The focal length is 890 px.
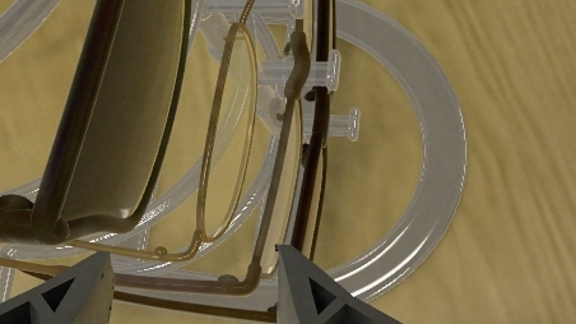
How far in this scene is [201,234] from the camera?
0.20m

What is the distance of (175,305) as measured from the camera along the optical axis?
0.31 metres

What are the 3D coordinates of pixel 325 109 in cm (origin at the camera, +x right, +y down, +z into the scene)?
(1.3, -1.9, 31.8)

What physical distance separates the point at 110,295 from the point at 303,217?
0.20 metres

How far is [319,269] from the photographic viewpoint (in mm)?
95

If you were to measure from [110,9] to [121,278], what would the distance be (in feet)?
0.44

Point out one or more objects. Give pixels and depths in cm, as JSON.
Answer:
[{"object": "brown plastic frame glasses", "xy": [311, 162], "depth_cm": 30.8}, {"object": "brown slim frame glasses", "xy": [266, 260], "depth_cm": 26.3}, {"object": "olive brown sunglasses", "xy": [136, 87], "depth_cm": 14.9}]

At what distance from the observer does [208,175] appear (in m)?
0.20

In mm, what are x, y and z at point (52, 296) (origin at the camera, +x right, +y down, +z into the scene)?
(-24, 13, 88)

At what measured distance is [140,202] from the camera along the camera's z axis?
0.17m

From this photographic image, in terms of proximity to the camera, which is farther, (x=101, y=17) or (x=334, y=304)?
(x=101, y=17)

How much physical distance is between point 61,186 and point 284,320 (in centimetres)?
4.6

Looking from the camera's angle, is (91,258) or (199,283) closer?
(91,258)

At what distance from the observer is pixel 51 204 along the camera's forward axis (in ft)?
0.41

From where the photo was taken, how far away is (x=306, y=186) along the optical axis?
1.003 feet

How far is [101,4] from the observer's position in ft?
0.43

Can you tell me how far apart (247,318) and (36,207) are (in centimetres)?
18.7

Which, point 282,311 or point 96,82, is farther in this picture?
point 96,82
